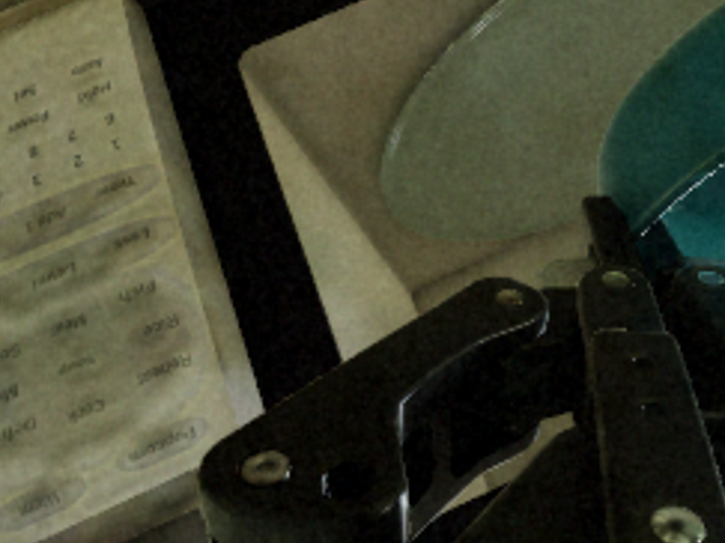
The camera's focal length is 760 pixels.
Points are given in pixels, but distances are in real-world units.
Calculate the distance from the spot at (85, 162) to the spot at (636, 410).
255mm.
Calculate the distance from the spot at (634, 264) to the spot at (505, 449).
40mm.
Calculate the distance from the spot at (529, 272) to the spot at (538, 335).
525mm.
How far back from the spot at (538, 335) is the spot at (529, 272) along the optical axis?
512mm.
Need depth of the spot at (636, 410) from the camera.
85mm.
